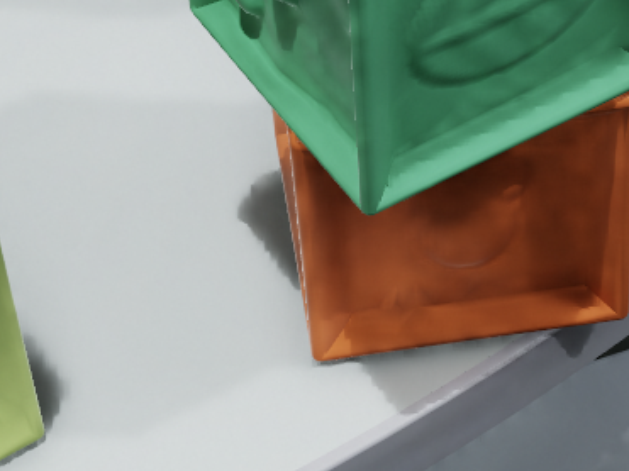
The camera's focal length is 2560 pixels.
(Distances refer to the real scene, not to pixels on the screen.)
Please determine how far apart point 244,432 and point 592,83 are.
About 3.3 in
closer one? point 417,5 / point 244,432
Point 417,5
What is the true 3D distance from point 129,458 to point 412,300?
About 2.1 in
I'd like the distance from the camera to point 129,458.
About 16.3 in
